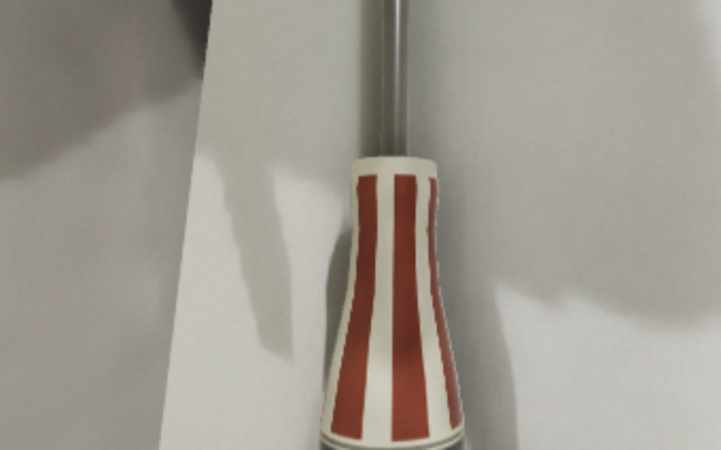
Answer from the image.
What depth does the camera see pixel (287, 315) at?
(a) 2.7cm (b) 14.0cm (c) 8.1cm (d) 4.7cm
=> (b)
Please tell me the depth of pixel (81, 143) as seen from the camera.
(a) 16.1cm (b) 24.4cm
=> (a)
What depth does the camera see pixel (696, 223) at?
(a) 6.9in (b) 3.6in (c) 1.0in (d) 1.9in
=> (b)
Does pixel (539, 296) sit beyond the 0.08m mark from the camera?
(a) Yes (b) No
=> (a)
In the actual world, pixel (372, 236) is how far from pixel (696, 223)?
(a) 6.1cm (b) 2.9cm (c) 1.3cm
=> (a)
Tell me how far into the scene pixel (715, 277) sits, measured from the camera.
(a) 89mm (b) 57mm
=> (a)
